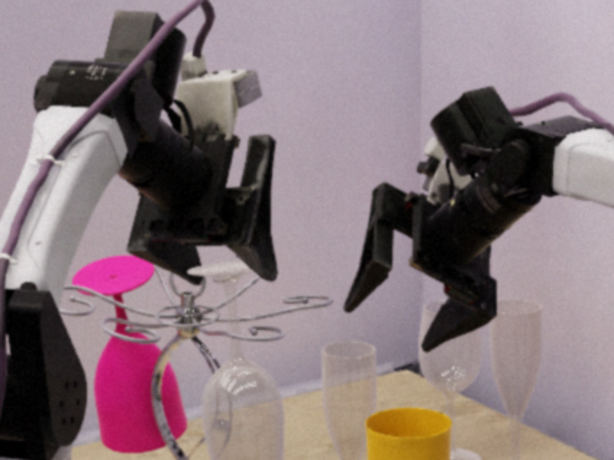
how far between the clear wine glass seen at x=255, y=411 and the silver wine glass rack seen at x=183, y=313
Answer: 0.5 ft
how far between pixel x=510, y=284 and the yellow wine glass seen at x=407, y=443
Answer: 2.0 ft
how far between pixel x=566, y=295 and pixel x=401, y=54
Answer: 1.2 ft
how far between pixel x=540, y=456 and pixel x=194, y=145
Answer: 2.7 ft
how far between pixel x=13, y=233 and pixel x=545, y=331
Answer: 3.9 ft
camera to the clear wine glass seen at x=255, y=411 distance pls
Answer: 6.6 ft
